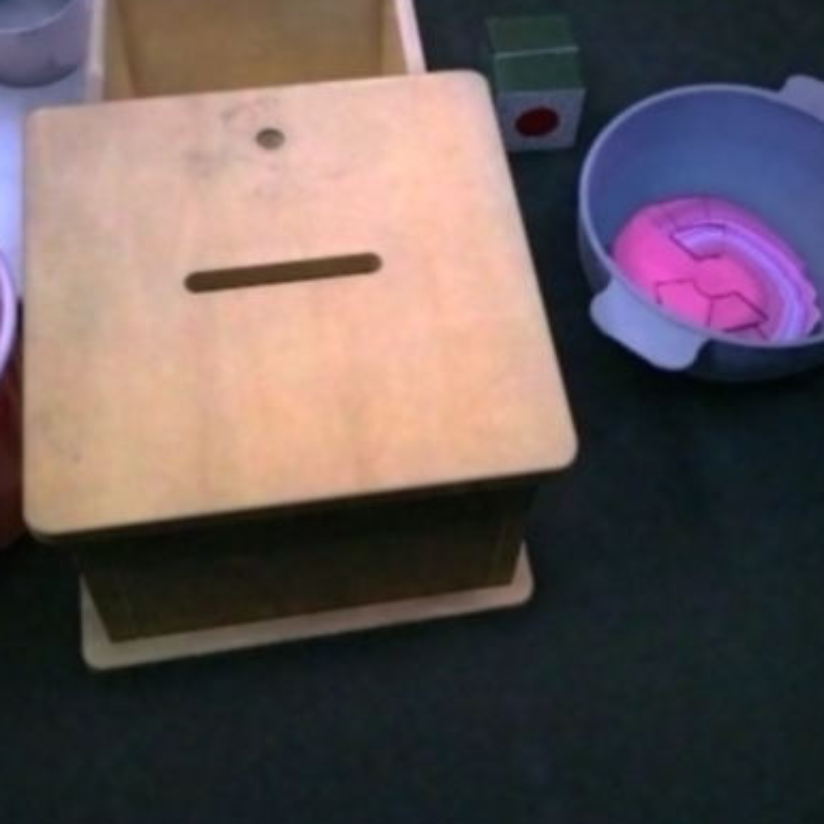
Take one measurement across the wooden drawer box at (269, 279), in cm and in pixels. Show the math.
Actual span: about 14.9 cm
Opposite edges: (24, 318), (526, 239)
Span in pixels = sqrt((526 - 24)^2 + (318 - 239)^2) = 508 px
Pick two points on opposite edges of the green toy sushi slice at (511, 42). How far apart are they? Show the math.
Actual span: about 4.0 cm
Opposite edges: (479, 52), (571, 25)
Span in pixels = sqrt((571 - 479)^2 + (52 - 25)^2) = 96 px
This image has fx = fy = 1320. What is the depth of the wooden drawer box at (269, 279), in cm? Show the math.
Distance = focal length * actual span / span in pixels = 1320 * 14.9 / 508 = 38.7 cm
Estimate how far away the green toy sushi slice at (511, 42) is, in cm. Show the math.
Distance = focal length * actual span / span in pixels = 1320 * 4.0 / 96 = 55.0 cm
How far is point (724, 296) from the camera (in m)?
0.512
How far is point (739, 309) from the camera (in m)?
0.510
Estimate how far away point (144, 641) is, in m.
0.433
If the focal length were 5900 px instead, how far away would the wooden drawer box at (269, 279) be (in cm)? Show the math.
Distance = focal length * actual span / span in pixels = 5900 * 14.9 / 508 = 173.1 cm
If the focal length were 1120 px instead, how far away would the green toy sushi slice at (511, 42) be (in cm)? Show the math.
Distance = focal length * actual span / span in pixels = 1120 * 4.0 / 96 = 46.7 cm
